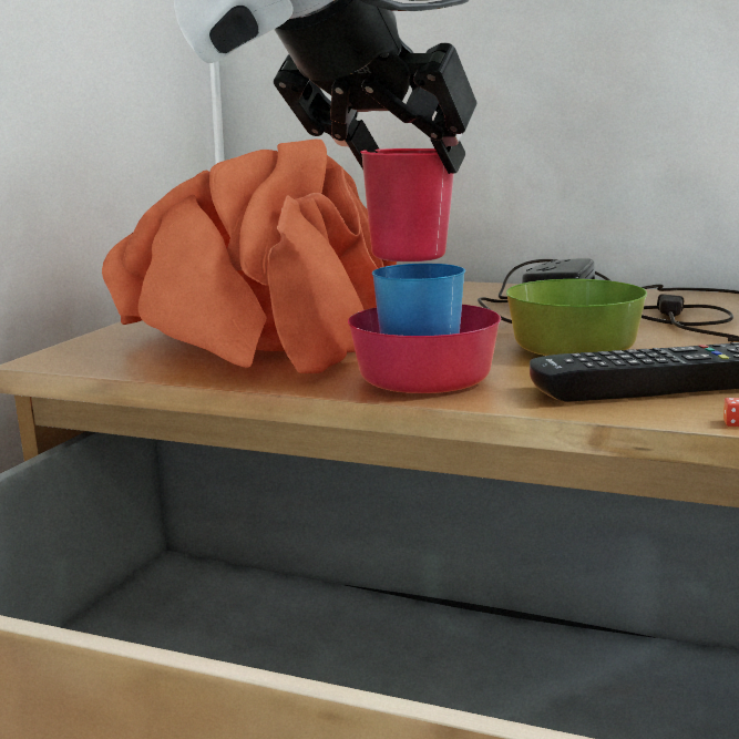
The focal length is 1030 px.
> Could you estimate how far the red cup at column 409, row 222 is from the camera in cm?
75.7 cm
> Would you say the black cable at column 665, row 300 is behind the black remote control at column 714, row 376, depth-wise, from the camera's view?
yes
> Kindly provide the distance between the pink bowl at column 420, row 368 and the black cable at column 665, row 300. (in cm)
34.8 cm
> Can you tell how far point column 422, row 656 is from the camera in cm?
86.7 cm
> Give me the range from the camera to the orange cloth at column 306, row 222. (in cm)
94.0 cm
